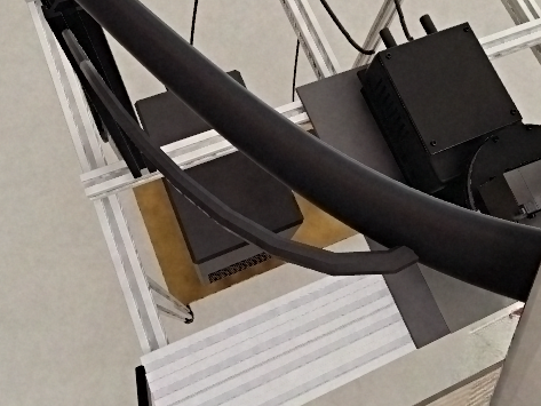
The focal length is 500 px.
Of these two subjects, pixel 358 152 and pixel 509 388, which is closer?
pixel 509 388

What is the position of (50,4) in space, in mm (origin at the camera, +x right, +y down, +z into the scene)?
(-93, -85, 208)

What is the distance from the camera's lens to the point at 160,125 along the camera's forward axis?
2.260ft

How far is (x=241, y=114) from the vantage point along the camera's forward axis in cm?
10.3

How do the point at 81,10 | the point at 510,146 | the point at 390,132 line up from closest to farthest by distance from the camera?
the point at 81,10, the point at 510,146, the point at 390,132

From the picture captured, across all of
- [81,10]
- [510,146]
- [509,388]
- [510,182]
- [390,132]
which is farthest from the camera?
[390,132]

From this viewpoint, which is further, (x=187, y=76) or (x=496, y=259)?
(x=187, y=76)

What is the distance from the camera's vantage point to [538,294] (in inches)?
2.49

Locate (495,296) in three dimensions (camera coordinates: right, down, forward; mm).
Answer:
(186, 77, 410)

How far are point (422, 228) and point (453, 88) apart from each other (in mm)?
341

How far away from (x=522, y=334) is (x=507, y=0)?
583 mm

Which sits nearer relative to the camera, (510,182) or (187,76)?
(187,76)

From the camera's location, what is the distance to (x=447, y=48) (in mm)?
395

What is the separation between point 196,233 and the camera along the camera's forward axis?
65.5 cm

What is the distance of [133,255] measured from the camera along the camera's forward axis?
16.42 inches

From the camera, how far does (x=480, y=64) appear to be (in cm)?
39.5

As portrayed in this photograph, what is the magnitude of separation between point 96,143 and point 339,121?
0.708 ft

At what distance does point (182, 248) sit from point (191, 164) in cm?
53.8

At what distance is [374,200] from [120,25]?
7.9 cm

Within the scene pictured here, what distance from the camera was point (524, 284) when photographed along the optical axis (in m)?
0.073

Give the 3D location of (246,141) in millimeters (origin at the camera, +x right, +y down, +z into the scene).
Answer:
(-5, -13, 103)

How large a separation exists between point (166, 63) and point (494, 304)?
0.378m

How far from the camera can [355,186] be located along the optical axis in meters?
0.090
